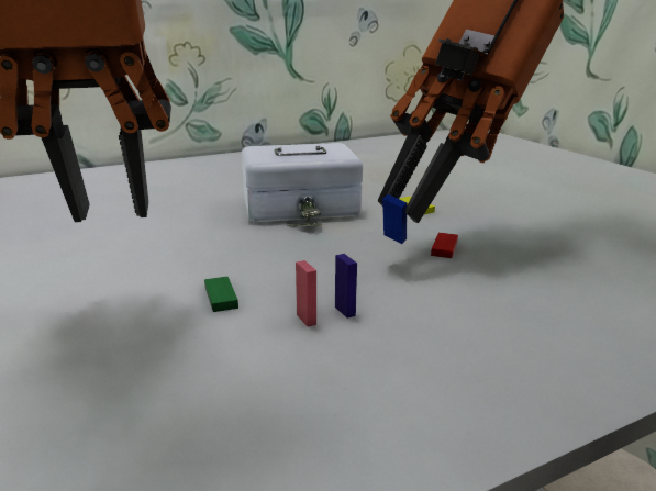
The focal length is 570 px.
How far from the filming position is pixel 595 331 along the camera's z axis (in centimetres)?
39.6

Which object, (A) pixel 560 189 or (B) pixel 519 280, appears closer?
(B) pixel 519 280

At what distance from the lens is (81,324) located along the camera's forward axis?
0.400m

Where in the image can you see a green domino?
[223, 287]

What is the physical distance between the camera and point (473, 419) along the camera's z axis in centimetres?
31.1

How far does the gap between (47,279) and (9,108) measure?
17.2 centimetres

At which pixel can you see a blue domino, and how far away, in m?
(395, 229), 0.470 m

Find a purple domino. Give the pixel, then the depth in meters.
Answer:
[348, 291], 0.401 meters

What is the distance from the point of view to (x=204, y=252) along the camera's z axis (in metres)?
0.519

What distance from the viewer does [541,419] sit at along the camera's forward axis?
311 millimetres

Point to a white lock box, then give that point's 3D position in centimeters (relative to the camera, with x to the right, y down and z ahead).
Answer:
[269,187], at (-5.8, -5.8, 57.2)

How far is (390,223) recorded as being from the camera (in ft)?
1.540

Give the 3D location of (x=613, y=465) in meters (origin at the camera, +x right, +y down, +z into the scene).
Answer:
(0.643, 0.495, 1.281)

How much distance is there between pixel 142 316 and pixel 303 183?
9.03 inches

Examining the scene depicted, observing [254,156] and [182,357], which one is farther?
[254,156]

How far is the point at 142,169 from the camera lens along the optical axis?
0.387 metres

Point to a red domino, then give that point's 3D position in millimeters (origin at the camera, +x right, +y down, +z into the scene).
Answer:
(444, 241), at (107, -4, 527)

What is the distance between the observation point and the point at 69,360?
1.179ft

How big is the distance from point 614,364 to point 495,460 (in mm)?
129

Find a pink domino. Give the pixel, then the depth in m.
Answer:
[306,304], 0.393 m

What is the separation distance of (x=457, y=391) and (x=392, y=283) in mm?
142

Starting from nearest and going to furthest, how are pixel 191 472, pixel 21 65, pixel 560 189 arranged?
pixel 191 472
pixel 21 65
pixel 560 189

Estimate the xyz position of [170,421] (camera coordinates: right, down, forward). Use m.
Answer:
(-0.085, 0.095, 0.308)
